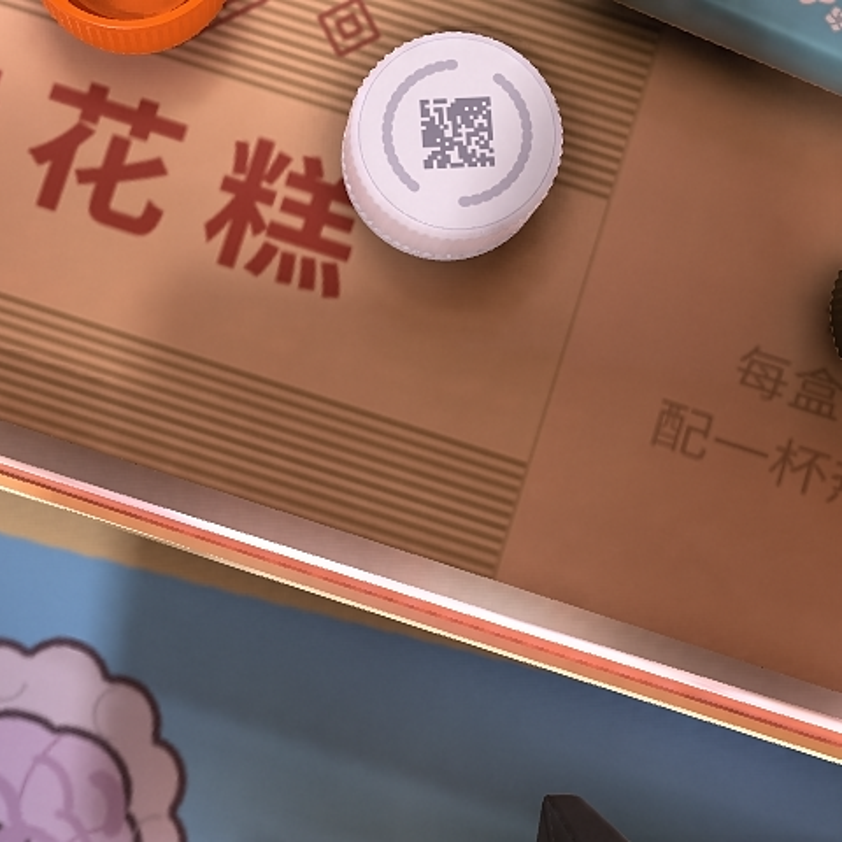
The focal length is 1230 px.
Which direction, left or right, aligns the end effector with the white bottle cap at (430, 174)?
right
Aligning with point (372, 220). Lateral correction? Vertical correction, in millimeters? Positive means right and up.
(19, 29)
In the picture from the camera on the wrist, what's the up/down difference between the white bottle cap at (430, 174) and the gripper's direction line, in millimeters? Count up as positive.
37
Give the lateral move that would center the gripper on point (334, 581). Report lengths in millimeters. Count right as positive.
11
